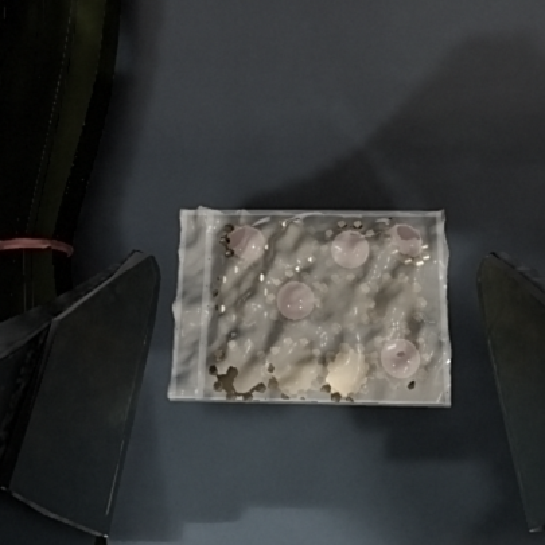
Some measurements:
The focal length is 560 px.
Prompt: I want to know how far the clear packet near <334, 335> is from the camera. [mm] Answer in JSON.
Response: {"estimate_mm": 158}

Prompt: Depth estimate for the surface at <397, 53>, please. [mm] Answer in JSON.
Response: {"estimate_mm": 189}

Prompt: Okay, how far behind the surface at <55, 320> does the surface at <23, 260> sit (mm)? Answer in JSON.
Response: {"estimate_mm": 64}

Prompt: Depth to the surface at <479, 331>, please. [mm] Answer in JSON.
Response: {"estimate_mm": 168}

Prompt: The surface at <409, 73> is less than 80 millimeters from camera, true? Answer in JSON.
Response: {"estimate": false}

